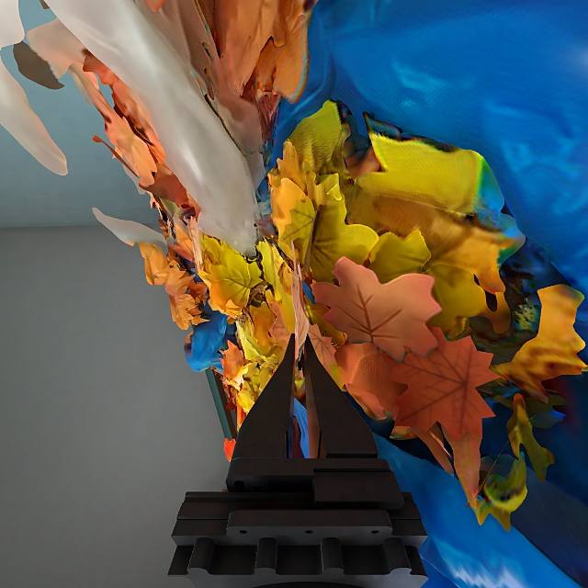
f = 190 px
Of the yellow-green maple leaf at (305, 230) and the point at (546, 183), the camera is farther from the yellow-green maple leaf at (305, 230).
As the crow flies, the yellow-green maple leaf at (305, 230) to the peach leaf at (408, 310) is 9.4 cm.
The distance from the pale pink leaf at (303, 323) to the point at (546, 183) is 12.1 cm.
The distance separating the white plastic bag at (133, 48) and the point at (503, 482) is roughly 35.3 cm.
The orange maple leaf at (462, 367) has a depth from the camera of 11.0 cm.
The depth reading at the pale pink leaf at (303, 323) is 12.0 cm.
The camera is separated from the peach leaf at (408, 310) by 12.1 cm.
